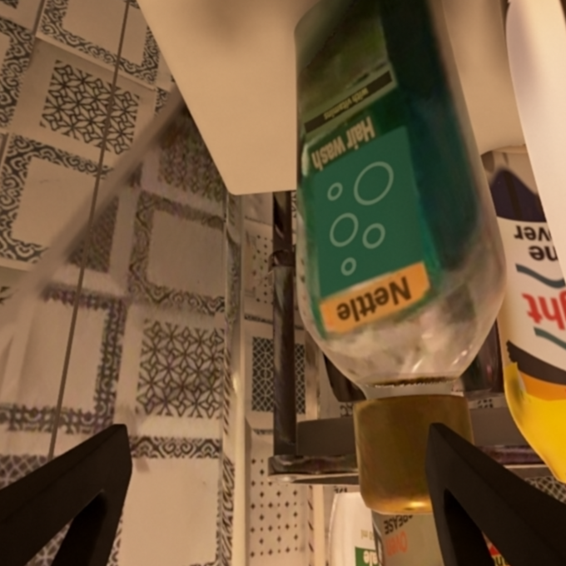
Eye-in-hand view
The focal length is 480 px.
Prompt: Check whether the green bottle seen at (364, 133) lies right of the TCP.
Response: yep

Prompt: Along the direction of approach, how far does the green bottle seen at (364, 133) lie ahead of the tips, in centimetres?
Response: 10.9 centimeters along the approach axis.

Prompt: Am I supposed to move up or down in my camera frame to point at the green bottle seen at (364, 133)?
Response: Up, in the image.

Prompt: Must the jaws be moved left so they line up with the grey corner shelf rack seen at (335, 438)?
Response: nope

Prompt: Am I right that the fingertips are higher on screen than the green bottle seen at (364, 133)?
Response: Nope.

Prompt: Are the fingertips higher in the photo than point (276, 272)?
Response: Nope.

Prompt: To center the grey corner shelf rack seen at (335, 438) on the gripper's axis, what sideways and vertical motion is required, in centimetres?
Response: Move 3.6 centimeters right and 24.2 centimeters down.

